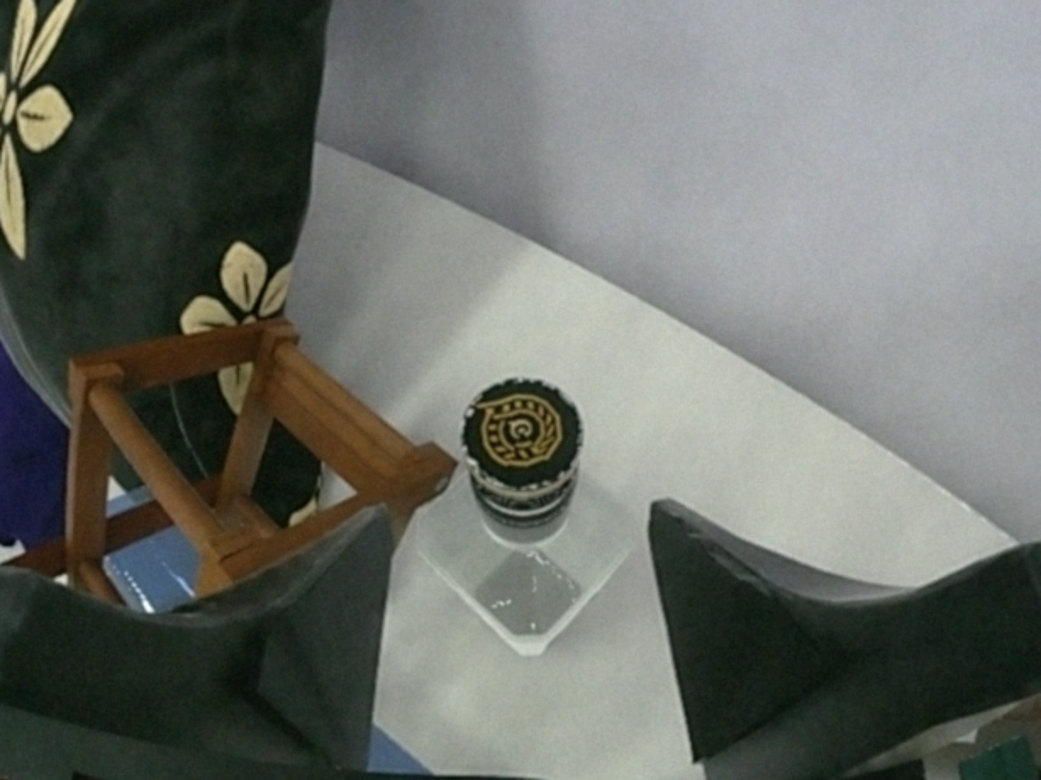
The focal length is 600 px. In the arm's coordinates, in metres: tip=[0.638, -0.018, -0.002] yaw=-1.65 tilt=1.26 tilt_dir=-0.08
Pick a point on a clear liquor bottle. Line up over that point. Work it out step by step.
Clear liquor bottle: pixel (484, 557)
Where the gripper would land: (521, 540)
Offset right in the image ≈ -0.013 m
Offset up in the image ≈ -0.003 m
Image right, in the arm's axes = (cos(yaw), sin(yaw)) = (cos(-1.65), sin(-1.65)) = (-0.079, -0.997)
Image up, in the arm's axes = (-sin(yaw), cos(yaw)) = (0.997, -0.079)
Move = offset right × image right + offset up × image up = -0.013 × (-0.079, -0.997) + (-0.003) × (0.997, -0.079) = (-0.002, 0.013) m
Goal = tip + move = (0.638, -0.018) + (-0.002, 0.013) = (0.636, -0.005) m
Distance to move = √((-0.002)² + 0.013²) = 0.013 m
Already lined up (within 0.02 m)? 0.013 < 0.02, so yes
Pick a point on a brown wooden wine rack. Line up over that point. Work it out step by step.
Brown wooden wine rack: pixel (378, 479)
Where the gripper would land: (521, 540)
Offset right in the image ≈ -0.066 m
Offset up in the image ≈ 0.048 m
Image right, in the arm's axes = (cos(yaw), sin(yaw)) = (cos(-1.65), sin(-1.65)) = (-0.079, -0.997)
Image up, in the arm's axes = (-sin(yaw), cos(yaw)) = (0.997, -0.079)
Move = offset right × image right + offset up × image up = -0.066 × (-0.079, -0.997) + 0.048 × (0.997, -0.079) = (0.053, 0.062) m
Goal = tip + move = (0.638, -0.018) + (0.053, 0.062) = (0.691, 0.044) m
Distance to move = √(0.053² + 0.062²) = 0.082 m
Already lined up (within 0.02 m)? 0.082 ≥ 0.02, so no
